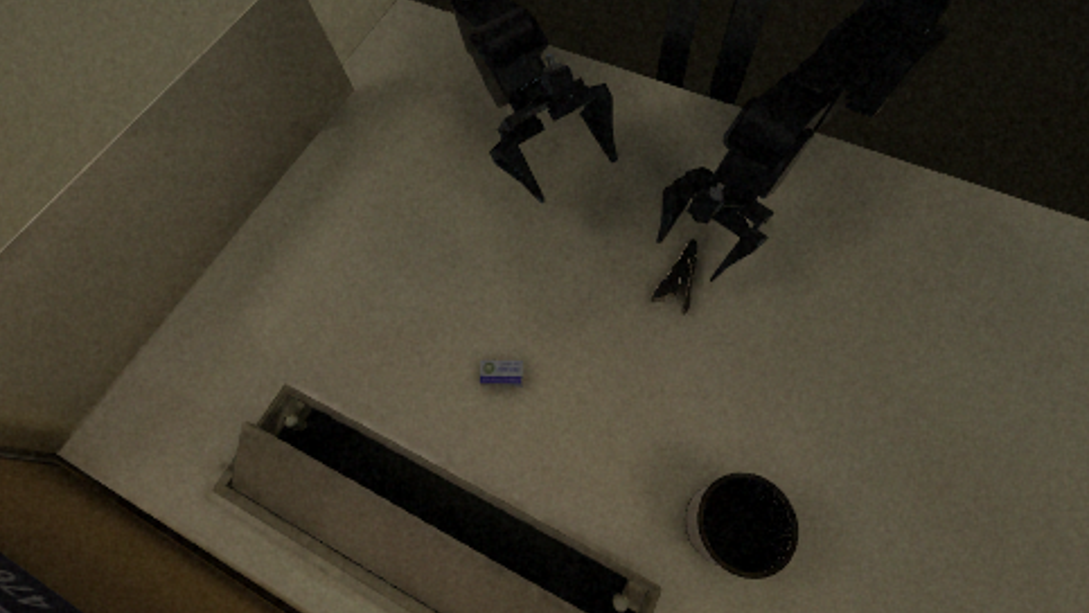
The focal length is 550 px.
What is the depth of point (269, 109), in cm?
74.3
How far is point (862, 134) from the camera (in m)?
1.702
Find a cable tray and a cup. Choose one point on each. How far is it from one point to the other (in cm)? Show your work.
Cable tray: pixel (474, 602), depth: about 55.9 cm
Cup: pixel (722, 528), depth: about 59.4 cm
Difference in the image plane: about 26.8 cm
Depth difference = 59.4 - 55.9 = 3.5 cm
Distance = sqrt(difference in the image plane^2 + depth difference^2) = sqrt(26.8^2 + 3.5^2) = 27.0 cm
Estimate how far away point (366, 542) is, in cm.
58.9
